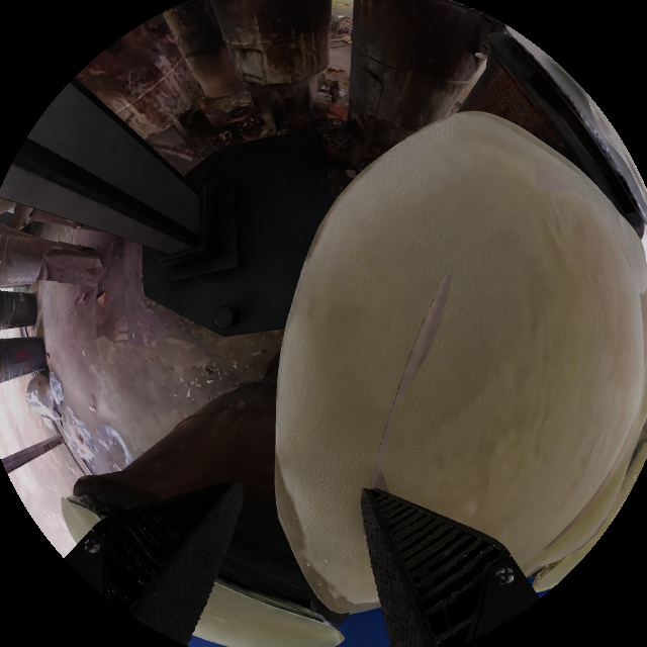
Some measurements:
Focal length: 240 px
Ranking the crumpled plastic sheet located at (x=77, y=434) and the brownish-pink block located at (x=83, y=268) by depth, the farther comes out as the crumpled plastic sheet.
Relative to the camera, the spot at (x=374, y=318) sits at a depth of 8.9cm.
As the crow flies, the crumpled plastic sheet located at (x=77, y=434) to the spot at (x=344, y=276) is 198.9cm.
The direct distance between the spot at (x=491, y=298) and the brownish-pink block located at (x=83, y=268) works out to 139.5cm.
The range from the camera to the spot at (x=270, y=187) is 57.0cm.
